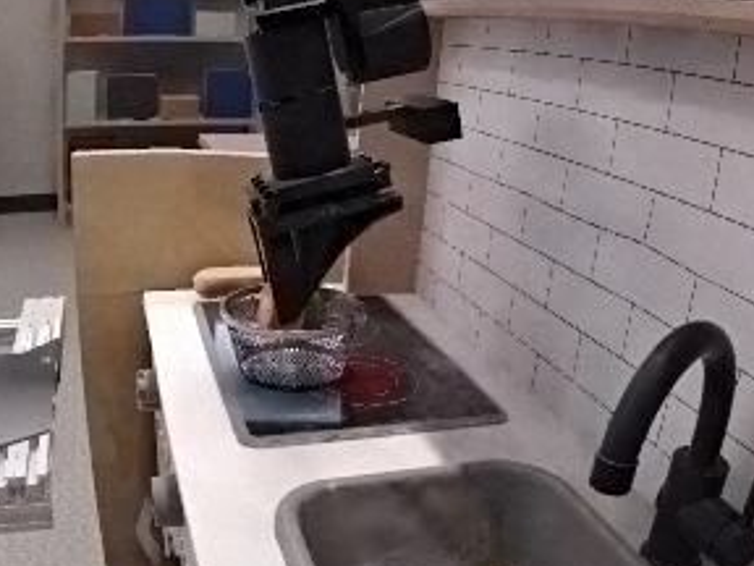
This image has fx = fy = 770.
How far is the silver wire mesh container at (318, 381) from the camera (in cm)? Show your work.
True size ≈ 8.9 cm
Edges: (230, 336), (355, 341)
Apparent size = √((355 - 230)² + (341 - 336)²) = 125 px
Distance = focal length × true size / apparent size = 770 × 8.9 / 125 = 54.8 cm
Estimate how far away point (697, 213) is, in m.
0.41
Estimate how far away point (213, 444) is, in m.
0.48
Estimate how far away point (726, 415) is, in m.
0.36
